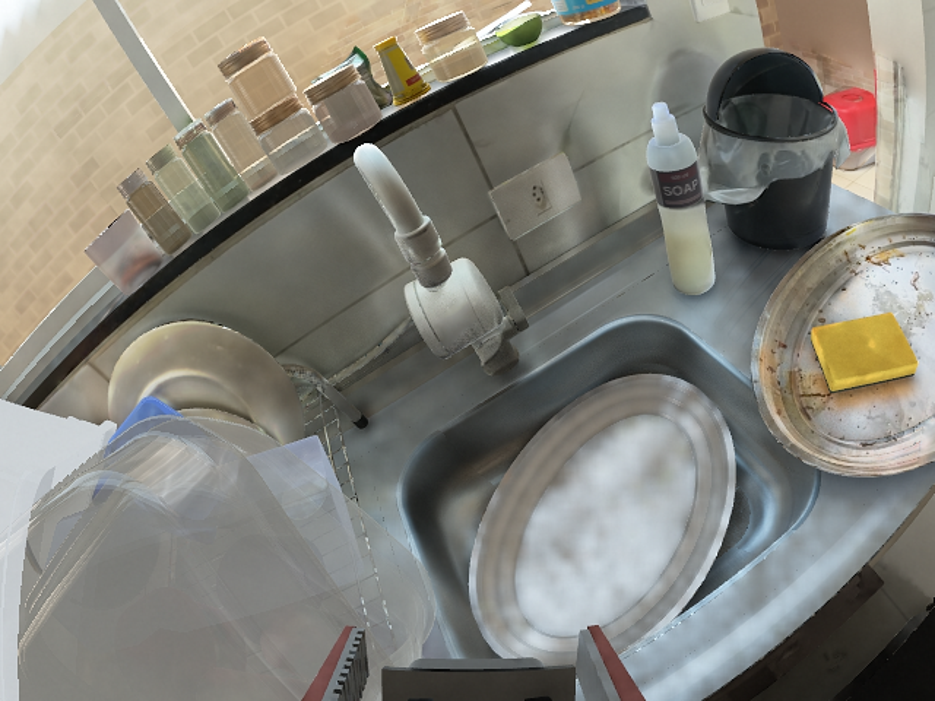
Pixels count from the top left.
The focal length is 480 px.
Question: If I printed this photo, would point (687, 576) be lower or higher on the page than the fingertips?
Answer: higher

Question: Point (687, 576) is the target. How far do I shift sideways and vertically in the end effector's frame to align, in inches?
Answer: right: 9.3, down: 5.5

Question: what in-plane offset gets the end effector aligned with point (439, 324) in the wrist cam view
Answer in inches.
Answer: left: 1.3, up: 5.3

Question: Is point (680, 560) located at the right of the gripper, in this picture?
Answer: yes

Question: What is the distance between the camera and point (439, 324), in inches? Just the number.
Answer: 21.1

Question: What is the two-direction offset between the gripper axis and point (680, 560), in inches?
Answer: right: 9.4, down: 5.1

